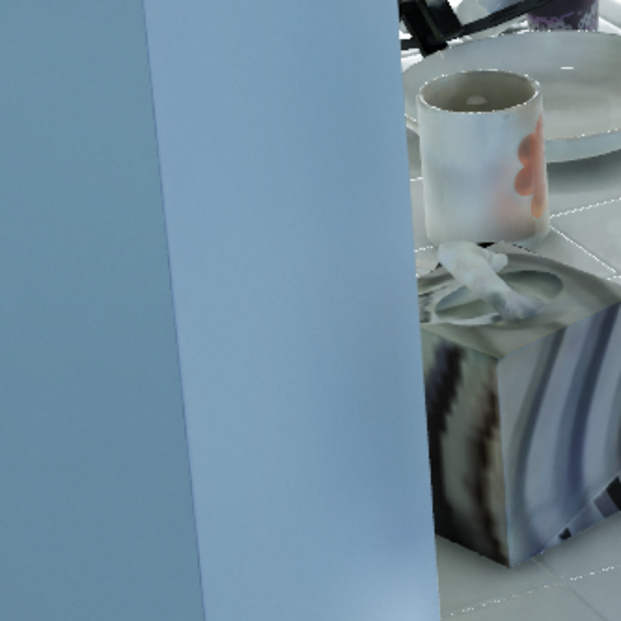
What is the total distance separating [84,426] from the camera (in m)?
1.518

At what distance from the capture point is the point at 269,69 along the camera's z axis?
1.489 metres

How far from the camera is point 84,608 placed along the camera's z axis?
1552 mm

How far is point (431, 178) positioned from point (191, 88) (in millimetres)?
786

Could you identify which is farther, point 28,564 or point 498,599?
point 498,599

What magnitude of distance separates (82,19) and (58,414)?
0.600 ft

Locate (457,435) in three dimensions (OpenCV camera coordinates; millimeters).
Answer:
(80, 68, 1859)

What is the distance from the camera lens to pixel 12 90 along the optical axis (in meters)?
1.444

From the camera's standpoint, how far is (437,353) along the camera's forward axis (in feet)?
6.064

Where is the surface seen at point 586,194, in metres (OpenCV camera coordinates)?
(0.189, -0.079, 2.335)

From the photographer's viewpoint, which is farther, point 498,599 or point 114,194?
point 498,599

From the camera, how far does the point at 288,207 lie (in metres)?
1.518

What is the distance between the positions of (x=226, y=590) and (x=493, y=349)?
0.299m

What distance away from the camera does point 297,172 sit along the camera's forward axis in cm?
151.3

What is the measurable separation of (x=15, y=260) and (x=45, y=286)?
2.0 cm

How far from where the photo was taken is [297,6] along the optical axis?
4.866 feet

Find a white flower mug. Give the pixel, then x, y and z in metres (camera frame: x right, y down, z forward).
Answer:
(502, 170), at (0.126, -0.092, 2.230)
